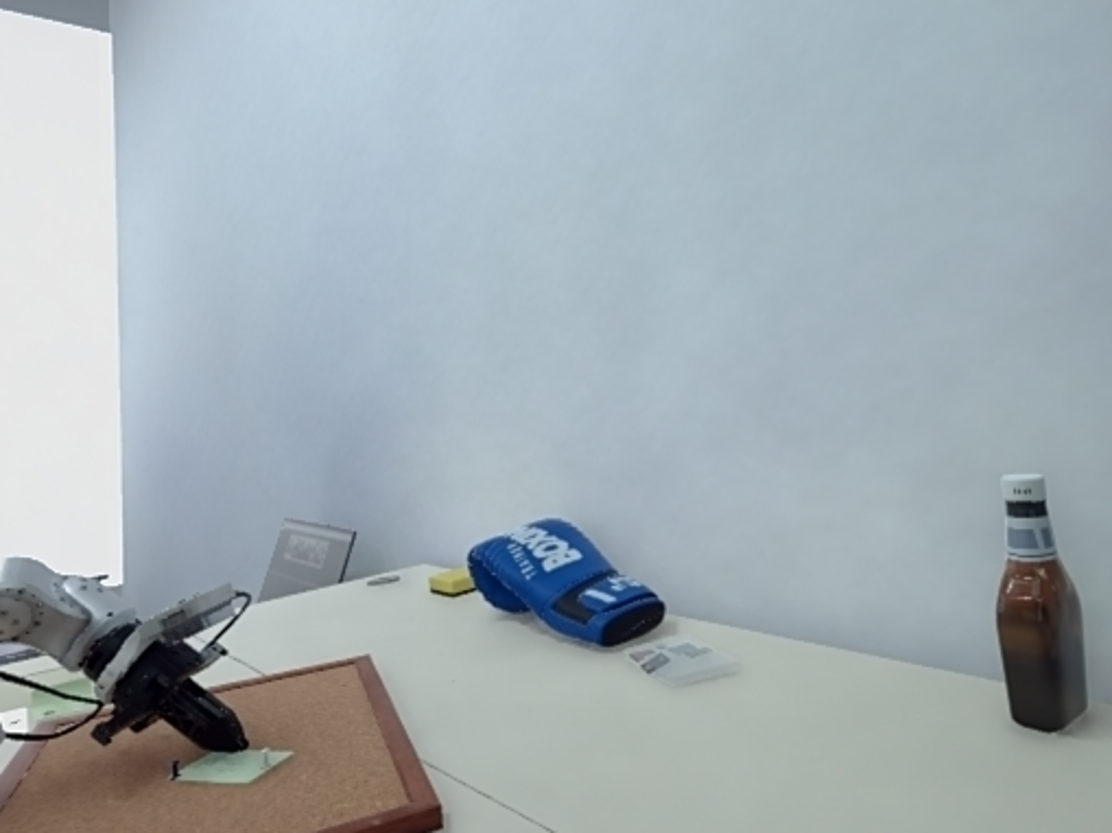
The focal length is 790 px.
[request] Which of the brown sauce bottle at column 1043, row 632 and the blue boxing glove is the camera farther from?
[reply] the blue boxing glove
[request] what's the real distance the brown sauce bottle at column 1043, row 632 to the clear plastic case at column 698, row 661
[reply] 33.8 centimeters
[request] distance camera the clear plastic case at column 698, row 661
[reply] 79.9 centimeters
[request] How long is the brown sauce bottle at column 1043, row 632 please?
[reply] 17.2 centimeters
